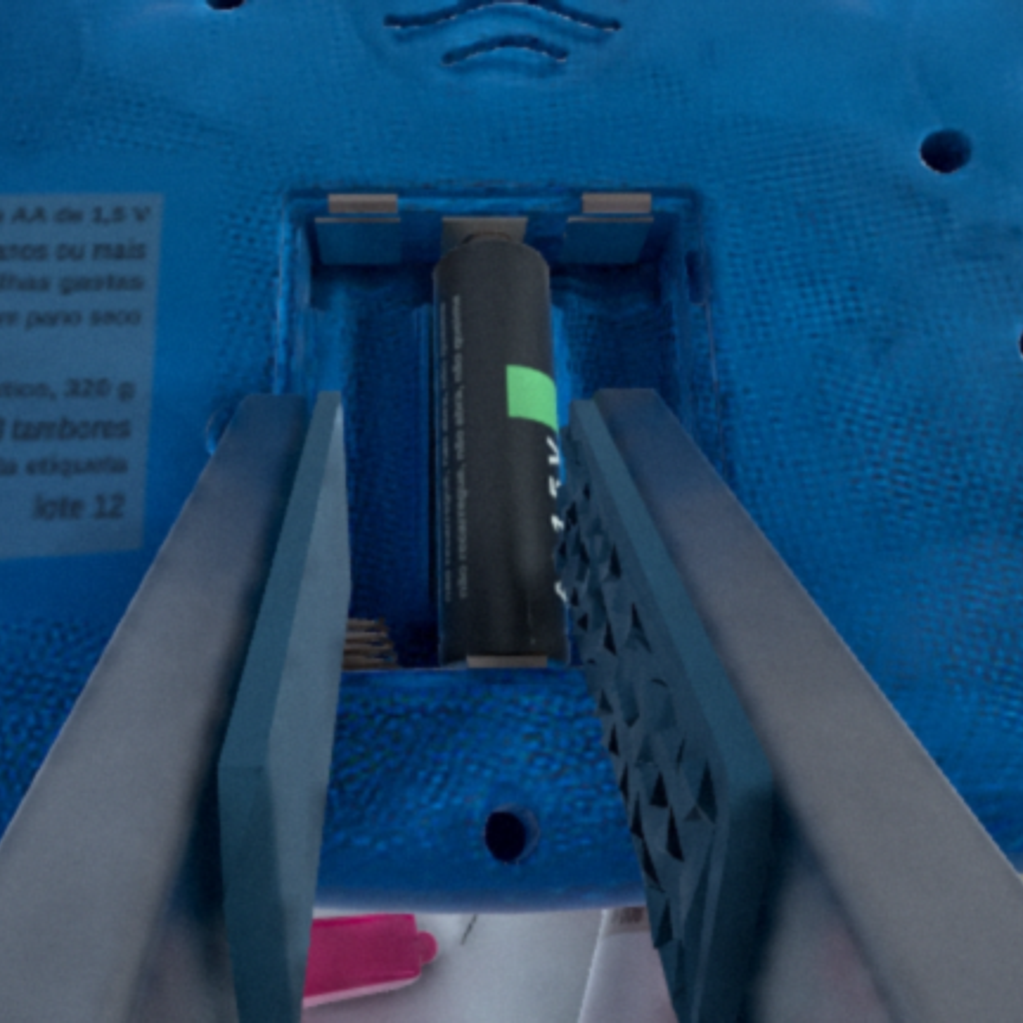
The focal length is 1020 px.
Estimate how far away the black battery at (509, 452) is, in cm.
11.6
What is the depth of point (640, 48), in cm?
12.7
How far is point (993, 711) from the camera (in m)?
0.103
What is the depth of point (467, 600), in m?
0.107
